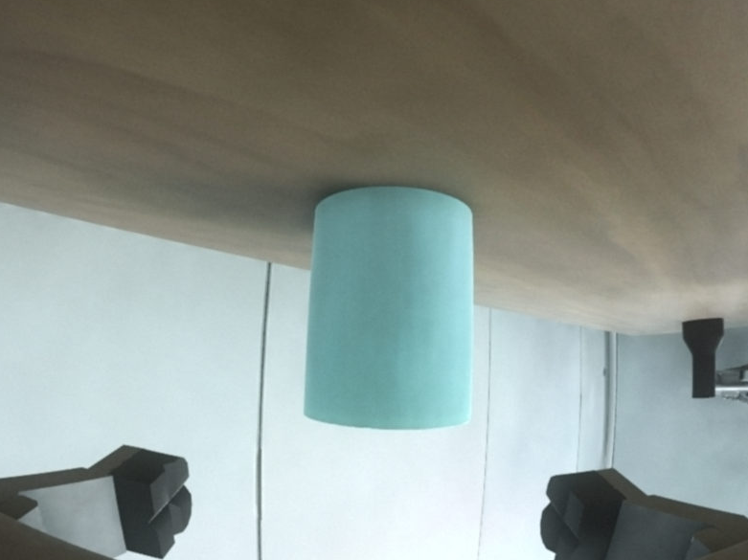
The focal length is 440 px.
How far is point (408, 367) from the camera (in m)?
0.133
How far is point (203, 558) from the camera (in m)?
0.262
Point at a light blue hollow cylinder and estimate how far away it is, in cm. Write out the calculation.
Location: (363, 289)
Edges: (386, 429), (394, 186)
Size in the image = √((394 - 386)² + (429 - 186)²) = 243 px
Physical size ≈ 7.9 cm
Depth = focal length · physical size / size in the image = 440 · 7.9 / 243 = 14.3 cm
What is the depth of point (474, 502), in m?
0.566
